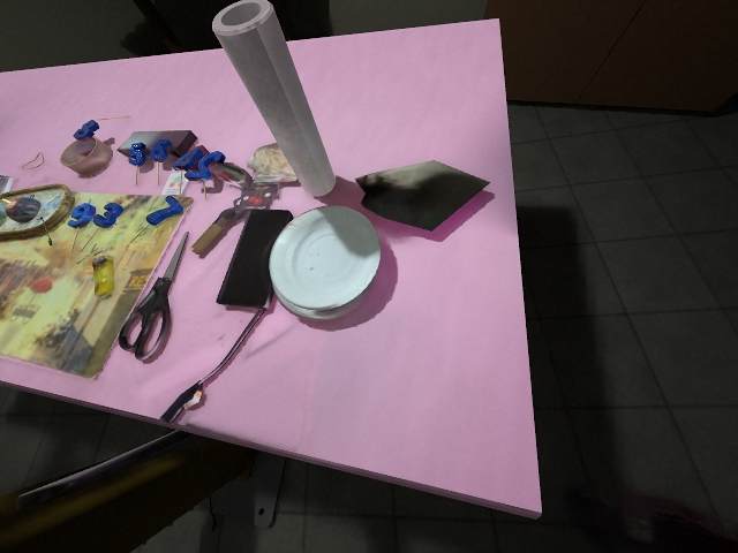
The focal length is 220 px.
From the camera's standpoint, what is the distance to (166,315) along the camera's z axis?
338 mm

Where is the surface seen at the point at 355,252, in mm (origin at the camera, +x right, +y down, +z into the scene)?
(-19, -34, 317)

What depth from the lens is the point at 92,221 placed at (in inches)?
17.38

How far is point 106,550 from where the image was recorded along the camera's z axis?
0.46m

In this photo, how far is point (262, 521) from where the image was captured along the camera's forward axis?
2.685 ft

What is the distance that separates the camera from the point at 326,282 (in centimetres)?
30.8

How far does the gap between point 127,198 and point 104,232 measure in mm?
78

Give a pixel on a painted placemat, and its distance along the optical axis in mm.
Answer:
(50,280), 403 mm

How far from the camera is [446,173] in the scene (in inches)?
13.05

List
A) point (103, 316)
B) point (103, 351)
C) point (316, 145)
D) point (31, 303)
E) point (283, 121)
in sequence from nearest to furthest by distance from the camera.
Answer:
point (283, 121) < point (316, 145) < point (103, 351) < point (103, 316) < point (31, 303)

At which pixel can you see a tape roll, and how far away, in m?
(98, 152), 0.487 m

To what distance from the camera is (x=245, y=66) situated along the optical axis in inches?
8.45

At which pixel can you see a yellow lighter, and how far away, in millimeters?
(103,278), 377 millimeters

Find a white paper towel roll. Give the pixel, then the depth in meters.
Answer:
(281,104), 0.247 meters

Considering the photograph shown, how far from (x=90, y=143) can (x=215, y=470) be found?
0.96 m

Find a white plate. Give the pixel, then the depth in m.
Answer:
(319,259), 0.323 m

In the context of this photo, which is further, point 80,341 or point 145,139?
point 145,139

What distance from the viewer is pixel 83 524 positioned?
16.49 inches

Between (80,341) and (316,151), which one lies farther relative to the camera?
(80,341)

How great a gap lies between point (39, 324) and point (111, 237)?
0.563 feet

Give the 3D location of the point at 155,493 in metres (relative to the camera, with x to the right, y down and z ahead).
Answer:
(-0.517, 0.525, 0.541)

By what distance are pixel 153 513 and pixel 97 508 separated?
0.16 meters
